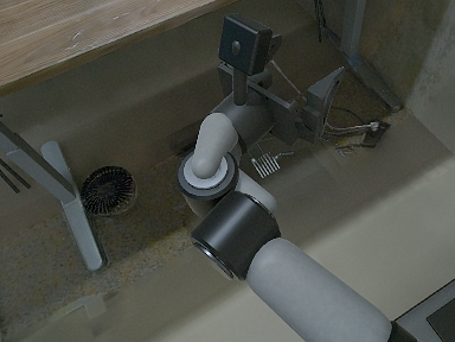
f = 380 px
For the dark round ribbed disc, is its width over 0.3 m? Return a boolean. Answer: False
